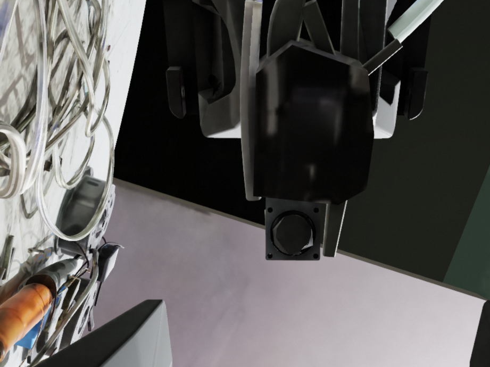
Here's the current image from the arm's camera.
**What is the remaining forward travel for the fingers to reach the white cord @ 9,190 (centimetres)?**
15.8 cm

**The white power cord @ 46,145, left of the hand or right of it?**
left

**How far ahead of the fingertips is the white power cord @ 46,145, measured along the gripper's pointing direction (centimetres)?**
26.9 cm

**left or right for the white cord @ 9,190**
left

**right shift needed to reach point 0,322?**
no

**In the direction the gripper is pointing, how far off is point 0,322 (centimetres)?**
23.8 cm

**How far ahead of the fingertips, along the gripper's axis, is point 307,67 (centimetres)?**
4.8 cm

